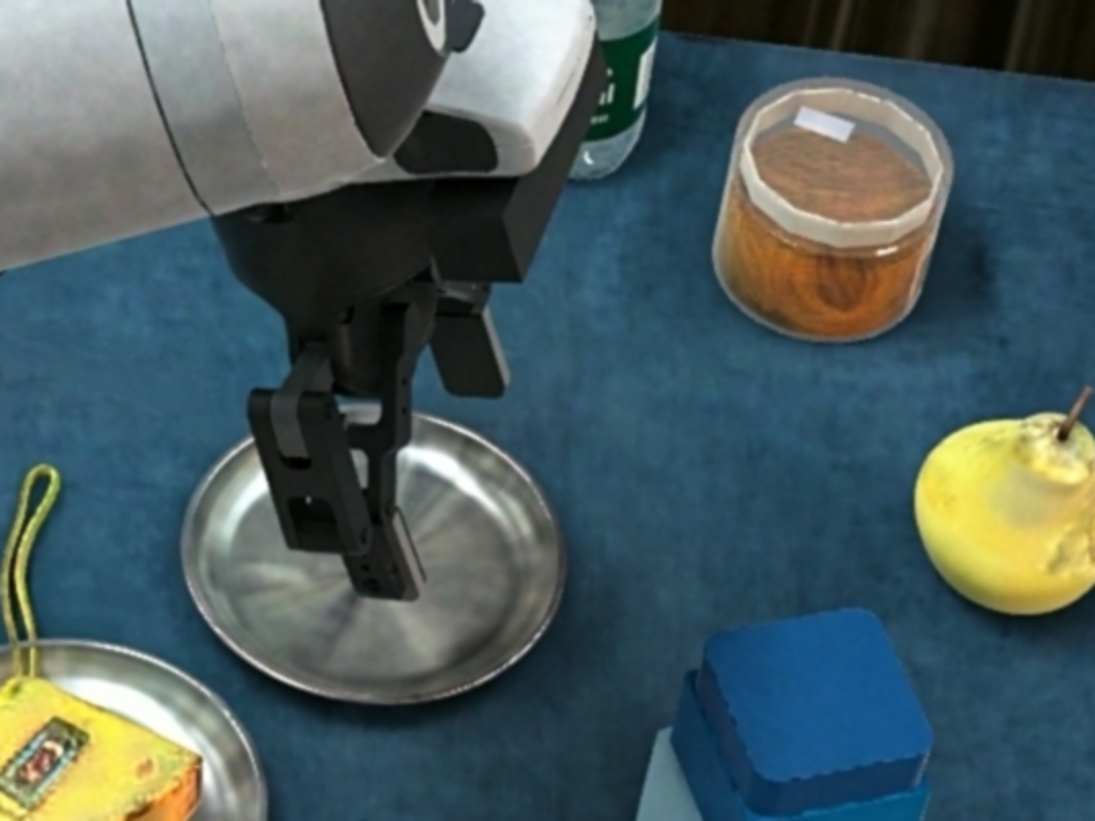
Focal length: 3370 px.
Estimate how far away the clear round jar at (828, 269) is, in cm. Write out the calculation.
True span ~ 8.3 cm
Edges: (714, 239), (918, 293)
Span in pixels = sqrt((918 - 714)**2 + (293 - 239)**2) = 211 px
Depth = focal length * true span / span in pixels = 3370 * 8.3 / 211 = 132.6 cm
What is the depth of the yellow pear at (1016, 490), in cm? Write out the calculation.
True span ~ 7.1 cm
Edges: (992, 421), (1057, 607)
Span in pixels = sqrt((1057 - 992)**2 + (607 - 421)**2) = 197 px
Depth = focal length * true span / span in pixels = 3370 * 7.1 / 197 = 121.5 cm
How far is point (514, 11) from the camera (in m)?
0.954
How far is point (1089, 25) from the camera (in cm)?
167.7
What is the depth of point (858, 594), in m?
1.243
